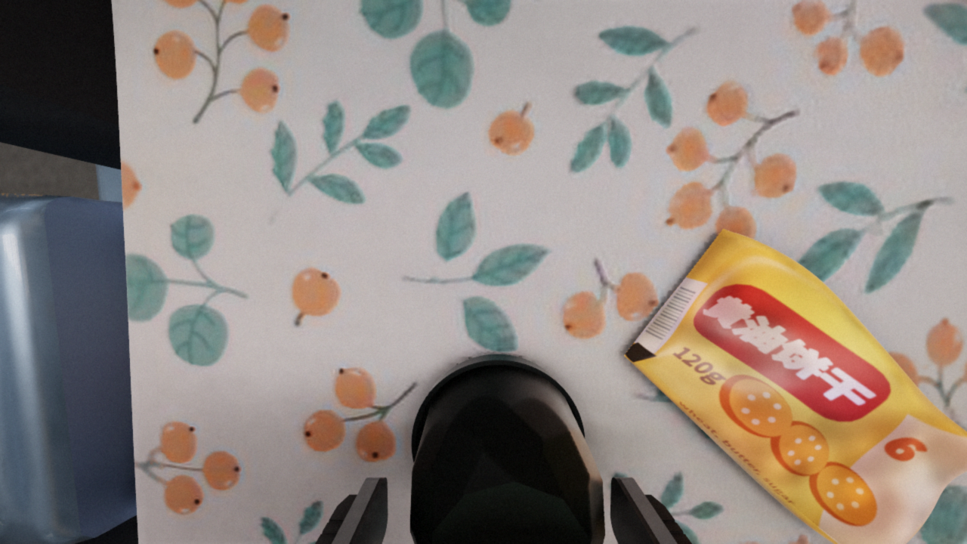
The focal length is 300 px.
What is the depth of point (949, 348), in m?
0.158
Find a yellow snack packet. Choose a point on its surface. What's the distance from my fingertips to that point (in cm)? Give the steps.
Where the fingertips would meet: pixel (498, 486), depth ≈ 12.1 cm
Yellow snack packet: pixel (733, 313), depth ≈ 14.1 cm
Ahead = object depth - fingertip depth = 14.1 - 12.1 = 2.0 cm
Right of the fingertips ≈ 11.1 cm
Down from the fingertips ≈ -6.7 cm
Total distance = sqrt(ahead^2 + right^2 + down^2) = sqrt(2.0^2 + 11.1^2 + (-6.7)^2) = 13.1 cm
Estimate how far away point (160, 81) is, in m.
0.148
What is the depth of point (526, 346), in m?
0.158
